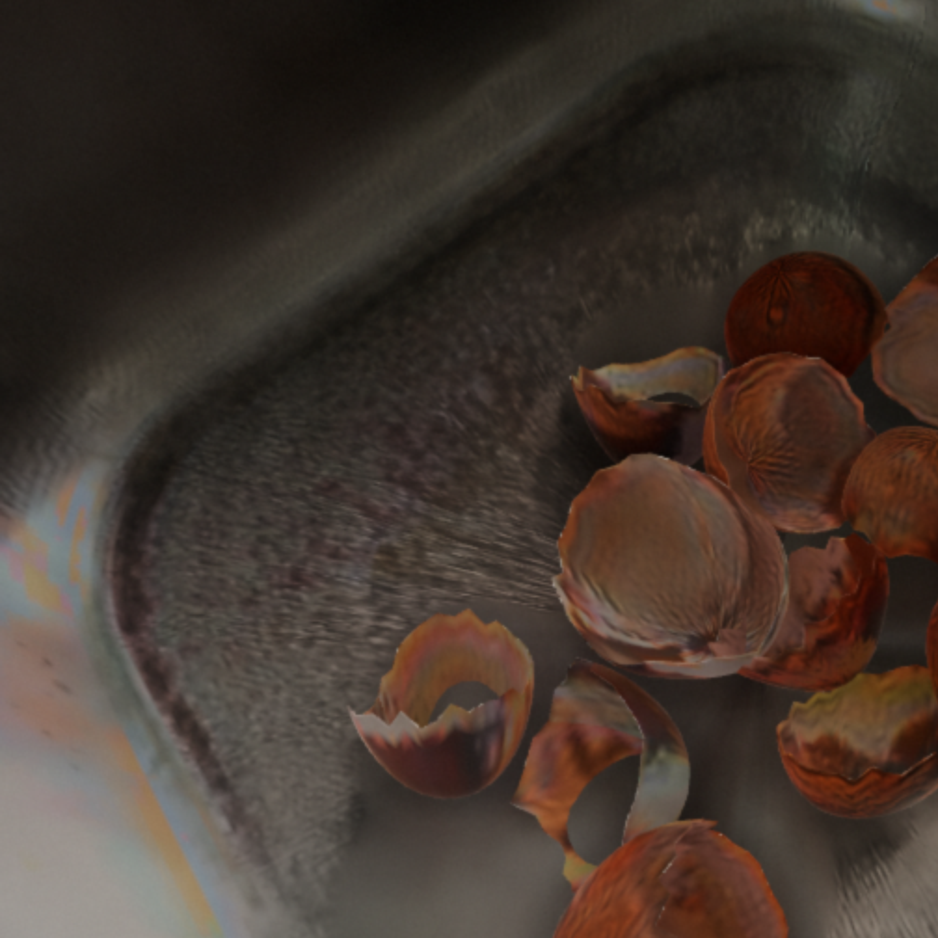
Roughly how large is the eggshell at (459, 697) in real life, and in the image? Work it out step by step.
True size ≈ 4.5 cm
Edge pixels: (393, 777), (513, 634)
Apparent size = √((513 − 393)² + (777 − 634)²) = 187 px
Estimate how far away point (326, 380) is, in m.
0.343
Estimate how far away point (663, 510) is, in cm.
28.0
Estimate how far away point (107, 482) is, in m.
0.339
